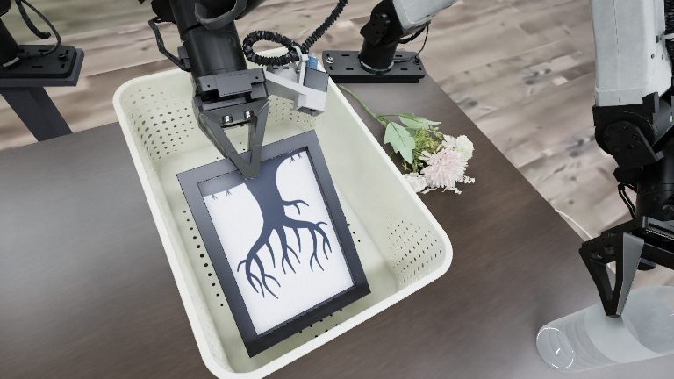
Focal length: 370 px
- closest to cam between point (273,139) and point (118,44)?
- point (273,139)
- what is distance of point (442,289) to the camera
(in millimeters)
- 515 mm
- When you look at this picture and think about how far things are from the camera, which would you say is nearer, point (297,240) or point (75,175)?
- point (297,240)
